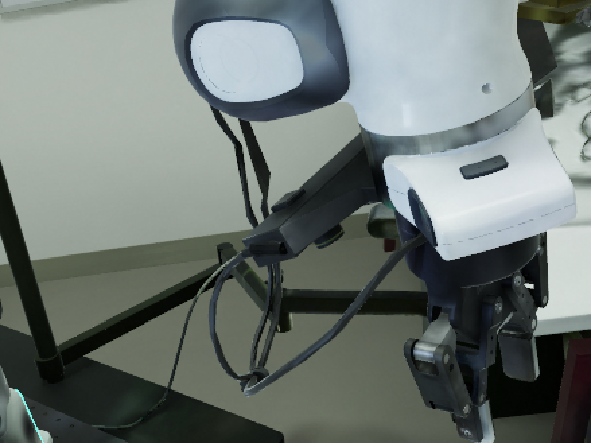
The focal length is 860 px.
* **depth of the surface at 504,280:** 52 cm.
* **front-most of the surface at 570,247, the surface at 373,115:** The surface at 373,115.
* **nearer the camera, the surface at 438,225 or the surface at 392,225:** The surface at 438,225.
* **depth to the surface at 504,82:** 43 cm.
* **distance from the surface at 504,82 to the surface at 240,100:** 13 cm.
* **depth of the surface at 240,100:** 46 cm.
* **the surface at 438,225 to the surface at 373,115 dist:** 7 cm.
